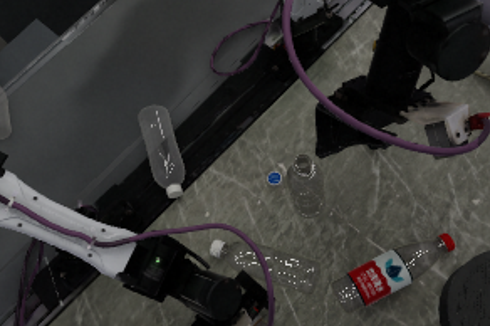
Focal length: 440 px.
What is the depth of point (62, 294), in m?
0.87
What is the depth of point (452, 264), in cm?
76.4
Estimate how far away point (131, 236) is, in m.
0.56
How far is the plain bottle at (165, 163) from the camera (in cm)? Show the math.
True size ≈ 20.4 cm
Edge pixels: (149, 105), (176, 198)
Size in pixels = sqrt((176 - 149)^2 + (198 - 105)^2) = 97 px
Depth = focal length * true size / size in pixels = 440 * 20.4 / 97 = 92.5 cm
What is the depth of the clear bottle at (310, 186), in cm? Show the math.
True size ≈ 6.3 cm
Edge pixels: (286, 186), (325, 186)
Size in pixels = 325 - 286 = 39 px
Depth = focal length * true size / size in pixels = 440 * 6.3 / 39 = 71.1 cm
